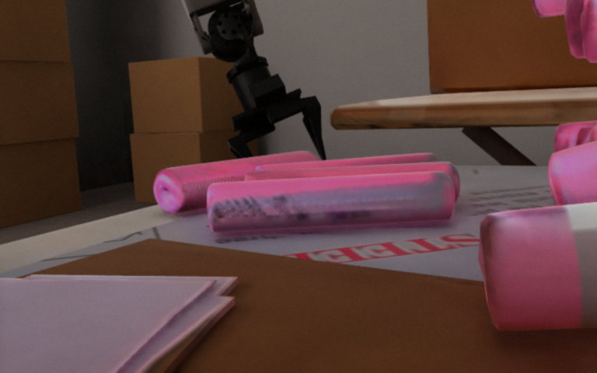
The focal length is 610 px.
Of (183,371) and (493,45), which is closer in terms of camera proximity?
(183,371)

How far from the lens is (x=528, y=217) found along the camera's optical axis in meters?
0.14

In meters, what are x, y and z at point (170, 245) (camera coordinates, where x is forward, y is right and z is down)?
(0.269, -0.056, 0.026)

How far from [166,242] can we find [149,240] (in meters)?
0.01

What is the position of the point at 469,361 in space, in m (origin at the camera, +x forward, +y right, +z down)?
(0.140, 0.039, 0.040)

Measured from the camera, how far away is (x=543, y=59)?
85.6 cm

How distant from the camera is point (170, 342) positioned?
0.15m

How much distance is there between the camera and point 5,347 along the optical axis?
0.15m

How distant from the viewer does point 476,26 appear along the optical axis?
2.962ft

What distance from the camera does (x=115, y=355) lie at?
0.459 feet

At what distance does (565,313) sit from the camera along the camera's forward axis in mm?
138

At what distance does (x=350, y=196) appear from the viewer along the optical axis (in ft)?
0.97

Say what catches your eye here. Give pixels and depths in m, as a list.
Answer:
- pink rolls (249, 208): 0.295 m

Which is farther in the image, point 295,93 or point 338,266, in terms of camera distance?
point 295,93

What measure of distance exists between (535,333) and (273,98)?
25.32 inches

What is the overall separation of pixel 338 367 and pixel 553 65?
81.5 cm

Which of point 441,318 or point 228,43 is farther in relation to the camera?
point 228,43

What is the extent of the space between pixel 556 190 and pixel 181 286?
0.11 meters
